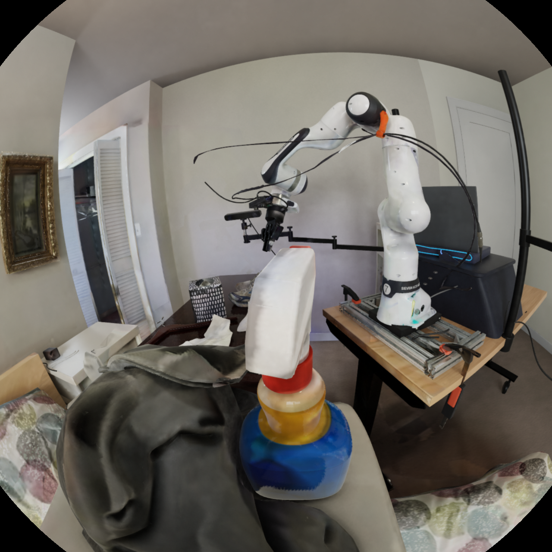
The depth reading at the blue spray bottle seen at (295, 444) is 137 millimetres.
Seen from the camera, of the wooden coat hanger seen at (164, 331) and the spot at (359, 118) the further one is the wooden coat hanger seen at (164, 331).
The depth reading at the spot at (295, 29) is 1024 millimetres.
